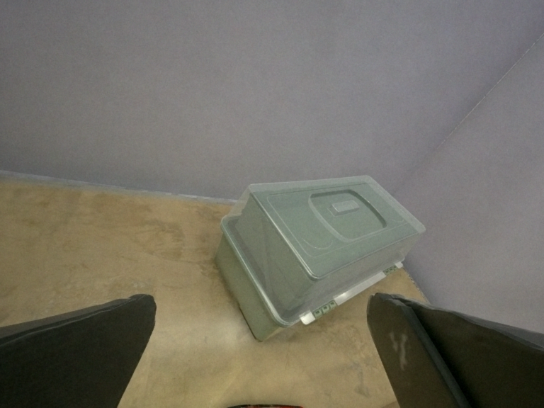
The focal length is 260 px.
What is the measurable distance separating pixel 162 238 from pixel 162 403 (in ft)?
0.926

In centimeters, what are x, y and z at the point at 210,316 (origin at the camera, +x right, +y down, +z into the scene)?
(-11.0, 19.9, 45.8)

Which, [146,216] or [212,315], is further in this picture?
[146,216]

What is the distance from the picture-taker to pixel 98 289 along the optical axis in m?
0.417

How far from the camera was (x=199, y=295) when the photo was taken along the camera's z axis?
478mm

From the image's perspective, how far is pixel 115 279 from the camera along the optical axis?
0.439m

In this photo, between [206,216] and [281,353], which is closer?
[281,353]

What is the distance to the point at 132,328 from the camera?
8.0 centimetres

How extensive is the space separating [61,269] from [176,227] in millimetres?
208

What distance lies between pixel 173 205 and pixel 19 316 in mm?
318

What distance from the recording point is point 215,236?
592 millimetres

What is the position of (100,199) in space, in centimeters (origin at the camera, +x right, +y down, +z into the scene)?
(-35.9, -1.0, 54.1)

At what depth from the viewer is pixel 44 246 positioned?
431 millimetres

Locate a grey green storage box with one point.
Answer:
[295, 260]

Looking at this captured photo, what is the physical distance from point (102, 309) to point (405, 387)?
0.082m

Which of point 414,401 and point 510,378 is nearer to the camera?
point 510,378

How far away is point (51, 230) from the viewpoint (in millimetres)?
454

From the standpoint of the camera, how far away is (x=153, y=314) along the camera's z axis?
9.3 cm
